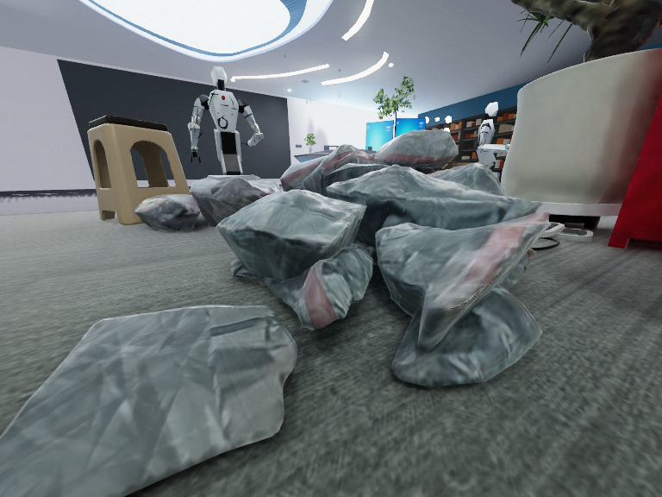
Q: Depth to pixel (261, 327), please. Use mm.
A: 246 mm
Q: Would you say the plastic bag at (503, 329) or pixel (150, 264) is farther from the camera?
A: pixel (150, 264)
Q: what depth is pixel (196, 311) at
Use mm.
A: 324 mm
